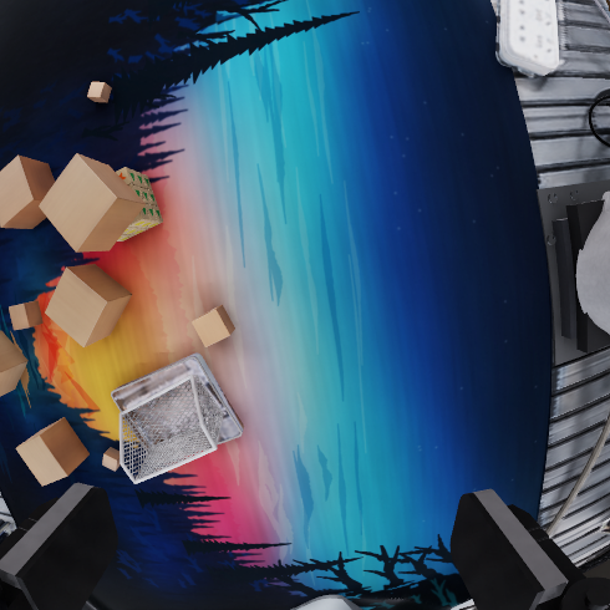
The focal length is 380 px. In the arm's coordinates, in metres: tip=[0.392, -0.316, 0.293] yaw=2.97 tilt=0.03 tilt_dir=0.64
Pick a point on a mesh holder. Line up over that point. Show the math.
Mesh holder: at (206, 430)
Where the gripper would land: (300, 308)
Error right in the image ≈ -0.086 m
Error up in the image ≈ -0.103 m
Image right, in the arm's axes = (cos(yaw), sin(yaw)) = (cos(2.97), sin(2.97)) = (-0.985, 0.171)
Image up, in the arm's axes = (-sin(yaw), cos(yaw)) = (-0.171, -0.985)
Move = error right × image right + error up × image up = -0.086 × (-0.985, 0.171) + (-0.103) × (-0.171, -0.985) = (0.102, 0.087) m
Target = tip + move = (0.392, -0.316) + (0.102, 0.087) = (0.494, -0.229) m
Length of the move = √(0.102² + 0.087²) = 0.134 m
Lined up to begin with (within 0.02 m)? 0.134 ≥ 0.02, so no
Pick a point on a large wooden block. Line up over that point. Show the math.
Large wooden block: at (13, 204)
Where the gripper would land: (300, 308)
Error right in the image ≈ -0.315 m
Error up in the image ≈ 0.111 m
Image right, in the arm's axes = (cos(yaw), sin(yaw)) = (cos(2.97), sin(2.97)) = (-0.985, 0.171)
Image up, in the arm's axes = (-sin(yaw), cos(yaw)) = (-0.171, -0.985)
Move = error right × image right + error up × image up = -0.315 × (-0.985, 0.171) + 0.111 × (-0.171, -0.985) = (0.291, -0.163) m
Target = tip + move = (0.392, -0.316) + (0.291, -0.163) = (0.683, -0.479) m
Length of the move = √(0.291² + (-0.163)²) = 0.334 m
Lined up to begin with (within 0.02 m)? 0.334 ≥ 0.02, so no
